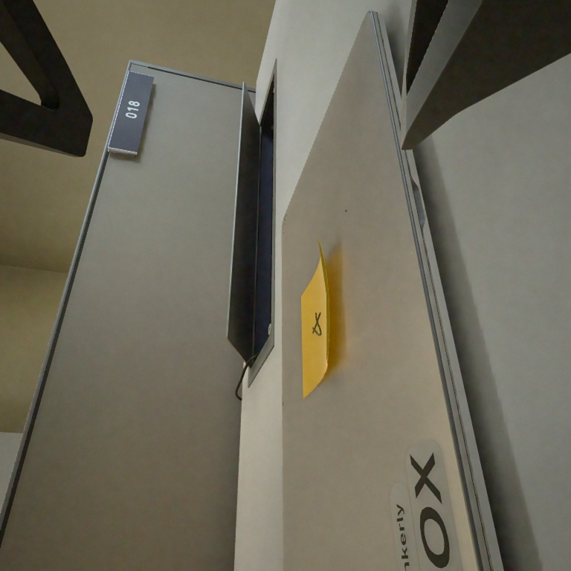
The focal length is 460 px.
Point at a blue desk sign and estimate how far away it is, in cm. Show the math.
Location: (126, 120)
Endpoints: (117, 111), (144, 117)
Size in pixels = sqrt((144 - 117)**2 + (117 - 111)**2) = 28 px
Actual size ~ 5.0 cm
Depth = focal length * actual size / size in pixels = 460 * 5.0 / 28 = 82.1 cm
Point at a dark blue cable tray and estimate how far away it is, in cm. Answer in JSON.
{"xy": [262, 305], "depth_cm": 66.1}
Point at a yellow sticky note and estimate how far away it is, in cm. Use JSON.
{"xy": [313, 292], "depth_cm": 31.5}
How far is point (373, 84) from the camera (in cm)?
25.9
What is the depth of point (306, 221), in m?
0.36
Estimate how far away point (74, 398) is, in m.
0.62
